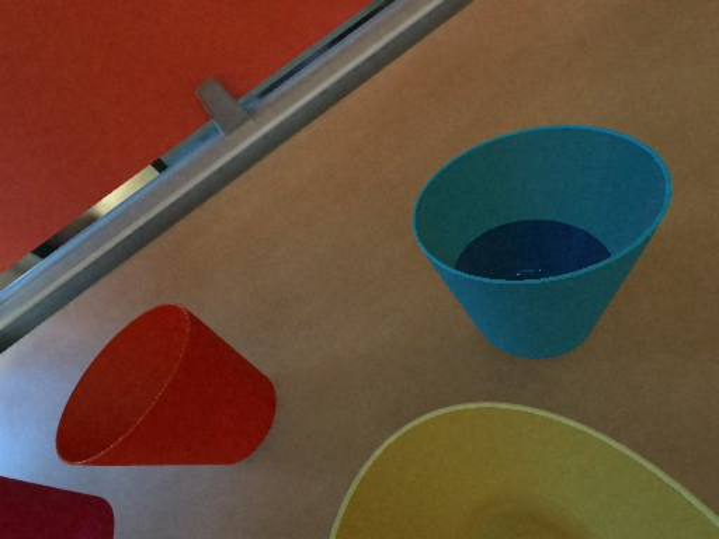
The blue plastic cup at [546, 265] sits 0.135 m from the camera.
The distance from the camera to the red plastic cup at [166, 416] comes out to 0.128 m.
The 3D distance between the red plastic cup at [166, 416] and the blue plastic cup at [546, 265] comes to 0.177 m.
Measured from the camera, the spot at [226, 139] is 0.498 m away.
The segment joining the spot at [218, 122] and the spot at [226, 139] has a length of 0.027 m.
The spot at [218, 122] sits 0.488 m from the camera.
The distance from the camera to the spot at [197, 93] comes out to 0.463 m.
Looking through the camera, the spot at [219, 84] is about 0.468 m away.
